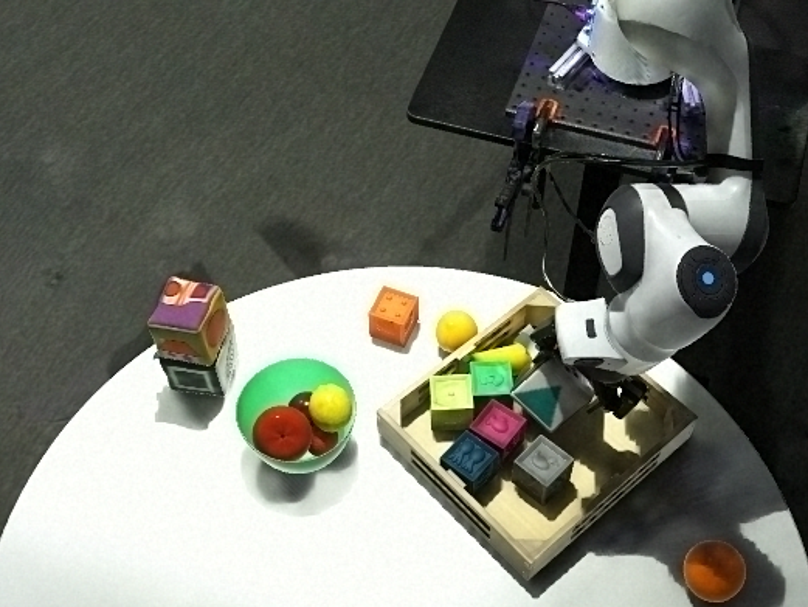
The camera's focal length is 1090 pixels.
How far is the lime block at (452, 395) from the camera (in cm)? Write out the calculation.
Physical span ≈ 7.2 cm
Edges: (452, 375), (452, 430)
Span in the image = 430 − 375 = 55 px
Distance from the camera = focal length × physical span ÷ span in the image = 1090 × 7.2 ÷ 55 = 142.7 cm
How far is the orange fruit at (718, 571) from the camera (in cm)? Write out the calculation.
Physical span ≈ 7.0 cm
Edges: (683, 571), (745, 571)
Span in the image = 745 − 683 = 62 px
Distance from the camera = focal length × physical span ÷ span in the image = 1090 × 7.0 ÷ 62 = 123.1 cm
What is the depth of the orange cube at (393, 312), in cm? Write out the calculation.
Physical span ≈ 7.4 cm
Edges: (384, 341), (401, 291)
Span in the image = √((401 − 384)² + (341 − 291)²) = 53 px
Distance from the camera = focal length × physical span ÷ span in the image = 1090 × 7.4 ÷ 53 = 152.2 cm
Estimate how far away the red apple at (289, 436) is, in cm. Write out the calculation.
Physical span ≈ 7.4 cm
Edges: (255, 419), (310, 446)
Span in the image = √((310 − 255)² + (446 − 419)²) = 61 px
Distance from the camera = focal length × physical span ÷ span in the image = 1090 × 7.4 ÷ 61 = 132.2 cm
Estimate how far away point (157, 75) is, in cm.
290.5
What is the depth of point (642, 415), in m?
1.443
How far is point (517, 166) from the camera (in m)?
1.680
